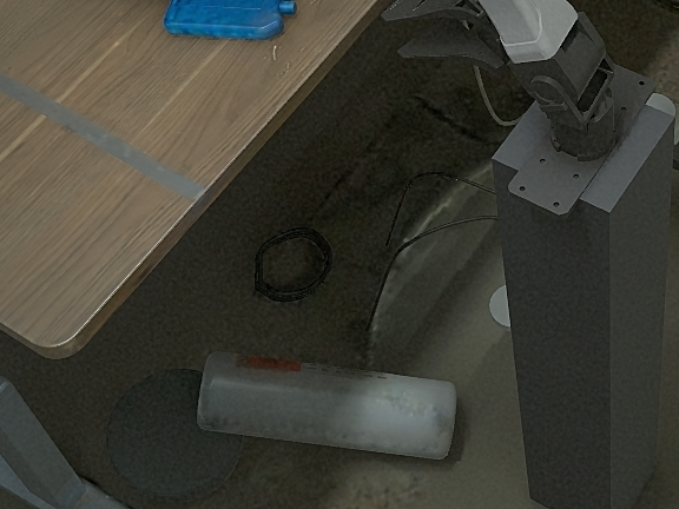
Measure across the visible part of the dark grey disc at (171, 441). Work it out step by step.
Physical size: about 20.9 cm
Opposite edges: (134, 384), (207, 494)
Apparent size = sqrt((207 - 134)^2 + (494 - 384)^2) = 132 px
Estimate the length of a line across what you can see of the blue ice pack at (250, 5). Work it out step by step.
Physical size: about 14.4 cm
Opposite edges: (171, 0), (296, 8)
Apparent size = sqrt((296 - 171)^2 + (8 - 0)^2) = 125 px
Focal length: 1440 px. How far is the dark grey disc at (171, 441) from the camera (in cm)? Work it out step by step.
Depth = focal length * physical size / apparent size = 1440 * 20.9 / 132 = 228.0 cm
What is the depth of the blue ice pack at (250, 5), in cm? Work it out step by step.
Depth = focal length * physical size / apparent size = 1440 * 14.4 / 125 = 165.9 cm
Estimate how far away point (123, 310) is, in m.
2.441
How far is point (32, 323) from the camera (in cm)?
141.1
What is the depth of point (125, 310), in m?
2.441
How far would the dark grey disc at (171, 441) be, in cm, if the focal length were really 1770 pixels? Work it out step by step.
Depth = focal length * physical size / apparent size = 1770 * 20.9 / 132 = 280.2 cm
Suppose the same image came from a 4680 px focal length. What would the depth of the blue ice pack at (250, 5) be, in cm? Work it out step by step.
Depth = focal length * physical size / apparent size = 4680 * 14.4 / 125 = 539.1 cm
